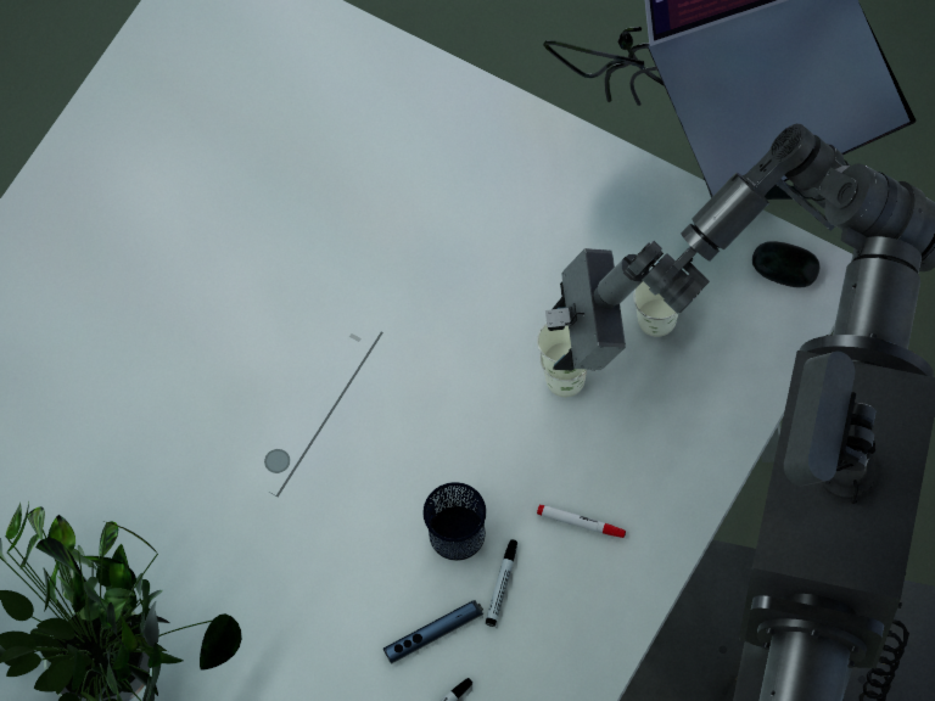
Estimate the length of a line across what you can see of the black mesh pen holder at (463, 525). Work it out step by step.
Real span ~ 8.5 cm
Opposite edges: (425, 521), (484, 521)
Span in pixels = 484 - 425 = 59 px
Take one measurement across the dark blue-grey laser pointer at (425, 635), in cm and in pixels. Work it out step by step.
Real span ~ 15.5 cm
Opposite edges: (387, 656), (481, 606)
Span in pixels = sqrt((481 - 387)**2 + (656 - 606)**2) = 106 px
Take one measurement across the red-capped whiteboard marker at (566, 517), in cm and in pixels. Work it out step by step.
Real span ~ 10.0 cm
Opposite edges: (538, 509), (603, 528)
Span in pixels = sqrt((603 - 538)**2 + (528 - 509)**2) = 68 px
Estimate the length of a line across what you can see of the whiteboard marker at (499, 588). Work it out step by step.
Real span ~ 10.3 cm
Opposite edges: (489, 626), (508, 559)
Span in pixels = sqrt((508 - 489)**2 + (626 - 559)**2) = 70 px
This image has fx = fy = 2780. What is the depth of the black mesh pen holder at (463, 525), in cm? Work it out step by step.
Depth = focal length * real span / span in pixels = 2780 * 8.5 / 59 = 400.5 cm
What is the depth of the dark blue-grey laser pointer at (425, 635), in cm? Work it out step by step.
Depth = focal length * real span / span in pixels = 2780 * 15.5 / 106 = 406.5 cm
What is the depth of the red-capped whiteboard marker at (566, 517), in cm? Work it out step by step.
Depth = focal length * real span / span in pixels = 2780 * 10.0 / 68 = 408.8 cm
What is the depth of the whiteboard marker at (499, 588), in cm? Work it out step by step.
Depth = focal length * real span / span in pixels = 2780 * 10.3 / 70 = 409.1 cm
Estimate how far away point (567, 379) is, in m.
4.122
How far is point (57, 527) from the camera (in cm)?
390.2
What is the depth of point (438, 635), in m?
4.036
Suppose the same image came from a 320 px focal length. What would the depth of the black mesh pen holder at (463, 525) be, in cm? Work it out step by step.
Depth = focal length * real span / span in pixels = 320 * 8.5 / 59 = 46.1 cm
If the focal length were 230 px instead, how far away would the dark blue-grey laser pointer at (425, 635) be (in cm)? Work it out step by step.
Depth = focal length * real span / span in pixels = 230 * 15.5 / 106 = 33.6 cm
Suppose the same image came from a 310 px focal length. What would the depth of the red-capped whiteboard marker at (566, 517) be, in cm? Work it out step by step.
Depth = focal length * real span / span in pixels = 310 * 10.0 / 68 = 45.6 cm
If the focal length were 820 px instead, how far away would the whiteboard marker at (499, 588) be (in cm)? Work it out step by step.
Depth = focal length * real span / span in pixels = 820 * 10.3 / 70 = 120.7 cm
